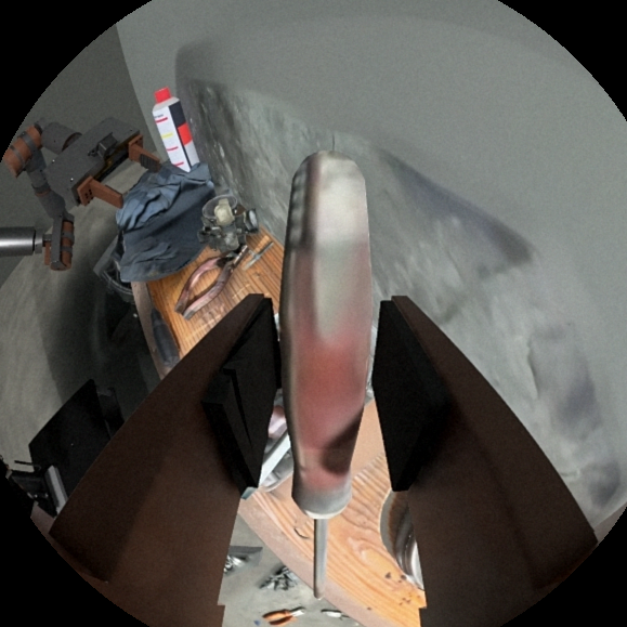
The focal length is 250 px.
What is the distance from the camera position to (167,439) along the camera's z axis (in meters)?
0.020

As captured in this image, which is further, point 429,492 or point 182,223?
point 182,223

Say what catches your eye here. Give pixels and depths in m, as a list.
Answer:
- white spray can (187, 156): 0.450 m
- screwdriver (322, 480): 0.056 m
- red handled pliers (221, 262): 0.331 m

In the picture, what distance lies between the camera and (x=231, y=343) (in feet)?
0.128

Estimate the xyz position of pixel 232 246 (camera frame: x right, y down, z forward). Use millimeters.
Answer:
(-112, -91, 317)

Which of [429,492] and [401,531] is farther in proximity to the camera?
[401,531]

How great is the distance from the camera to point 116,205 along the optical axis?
9.34 inches

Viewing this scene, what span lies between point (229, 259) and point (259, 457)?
13.07 inches

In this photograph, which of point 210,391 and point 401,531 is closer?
point 210,391

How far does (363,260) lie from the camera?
0.063 metres

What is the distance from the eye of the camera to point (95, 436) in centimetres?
40.9

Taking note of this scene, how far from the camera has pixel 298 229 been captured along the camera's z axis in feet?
0.210

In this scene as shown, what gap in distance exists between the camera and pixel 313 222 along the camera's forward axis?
0.202ft

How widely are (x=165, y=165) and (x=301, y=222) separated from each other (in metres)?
0.612

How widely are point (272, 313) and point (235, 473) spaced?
3.7 centimetres

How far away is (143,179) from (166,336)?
482mm

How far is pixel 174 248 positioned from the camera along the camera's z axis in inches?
14.60

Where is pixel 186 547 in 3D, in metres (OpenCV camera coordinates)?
(-0.015, 0.027, 0.017)
